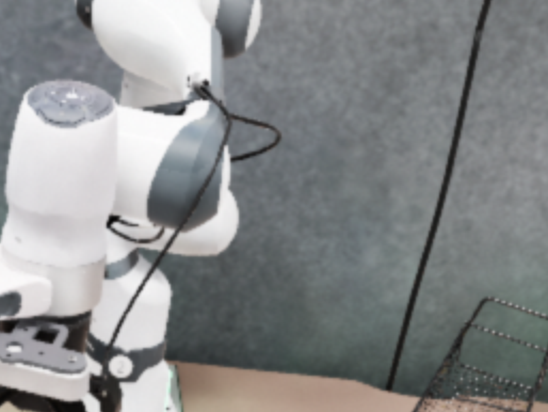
| 3D distance between the point at (x=203, y=193) and the point at (x=267, y=33) (m) | 0.80 |
| the point at (x=203, y=193) distance to camera (m) | 0.95 |
| depth to the point at (x=148, y=346) (m) | 1.58 |
| sensor-to-point at (x=182, y=385) distance (m) | 1.78 |
| the point at (x=395, y=86) distance from lens (m) | 1.77 |
| depth at the point at (x=103, y=80) (m) | 1.71 |
